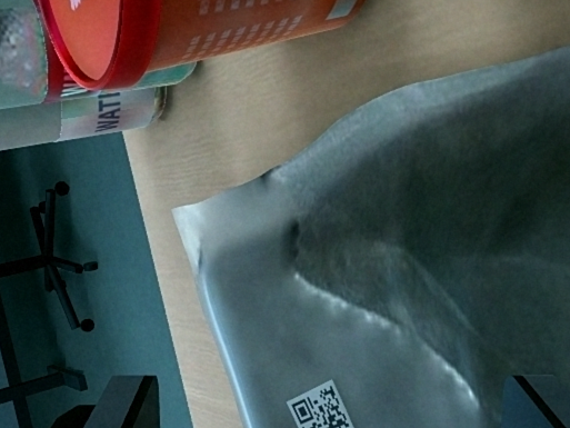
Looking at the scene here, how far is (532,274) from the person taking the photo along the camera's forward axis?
0.697 feet

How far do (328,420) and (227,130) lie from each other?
0.176m

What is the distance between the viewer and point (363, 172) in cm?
30.2

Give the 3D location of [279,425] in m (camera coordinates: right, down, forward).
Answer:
(-0.002, 0.091, 0.364)

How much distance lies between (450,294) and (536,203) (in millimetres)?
44

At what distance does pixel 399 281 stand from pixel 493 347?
0.051 meters

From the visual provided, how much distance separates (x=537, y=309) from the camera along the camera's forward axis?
0.702 feet

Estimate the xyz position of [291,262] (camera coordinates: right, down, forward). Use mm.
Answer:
(3, 20, 340)

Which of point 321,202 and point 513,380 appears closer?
point 513,380

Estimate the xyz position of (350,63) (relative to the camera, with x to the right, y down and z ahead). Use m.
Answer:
(0.026, -0.059, 0.340)

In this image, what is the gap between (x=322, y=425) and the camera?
1.103 feet

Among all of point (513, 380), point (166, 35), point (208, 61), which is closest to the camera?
point (513, 380)

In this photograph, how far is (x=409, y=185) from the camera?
0.898ft

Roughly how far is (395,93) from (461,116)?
34 mm

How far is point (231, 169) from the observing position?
1.483 feet

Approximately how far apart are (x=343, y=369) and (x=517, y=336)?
10.8cm

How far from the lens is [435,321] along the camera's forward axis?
259mm

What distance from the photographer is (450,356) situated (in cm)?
25.5

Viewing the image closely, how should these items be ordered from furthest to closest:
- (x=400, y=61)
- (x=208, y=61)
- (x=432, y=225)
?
(x=208, y=61) > (x=400, y=61) > (x=432, y=225)

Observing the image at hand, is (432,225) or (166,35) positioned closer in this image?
(432,225)

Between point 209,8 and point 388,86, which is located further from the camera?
point 388,86

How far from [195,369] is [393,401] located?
0.946 feet

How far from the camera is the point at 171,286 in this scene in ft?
1.859
